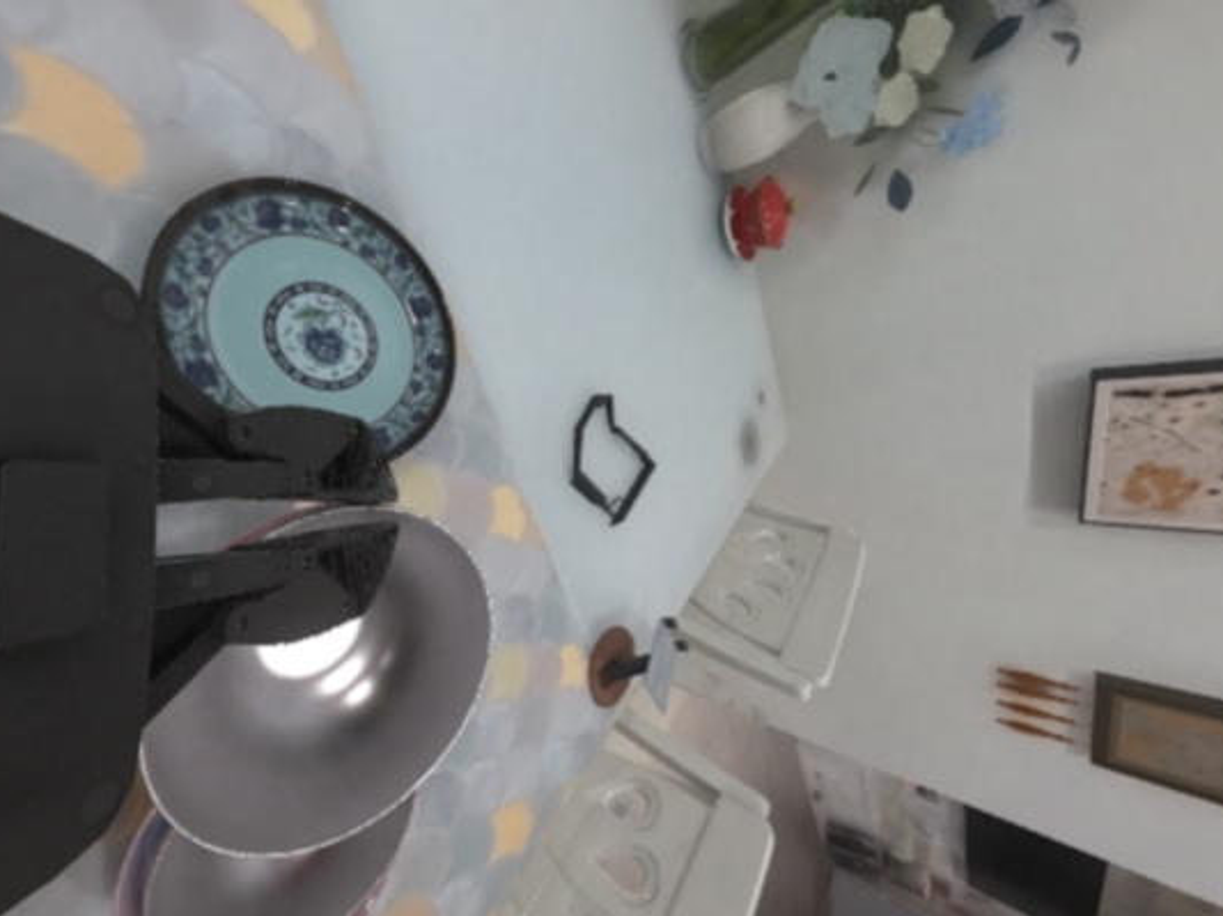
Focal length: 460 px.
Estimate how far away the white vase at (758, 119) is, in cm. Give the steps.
Real size ≈ 8.9 cm
Edges: (746, 94), (775, 152)
Apparent size = √((775 - 746)² + (152 - 94)²) = 65 px
Depth = focal length × real size / apparent size = 460 × 8.9 / 65 = 63.0 cm
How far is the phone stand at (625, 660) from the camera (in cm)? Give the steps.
Real size ≈ 10.2 cm
Edges: (592, 657), (674, 666)
Apparent size = √((674 - 592)² + (666 - 657)²) = 82 px
Depth = focal length × real size / apparent size = 460 × 10.2 / 82 = 57.2 cm
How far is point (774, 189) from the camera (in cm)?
69.7
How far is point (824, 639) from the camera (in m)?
0.69
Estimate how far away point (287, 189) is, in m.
0.27
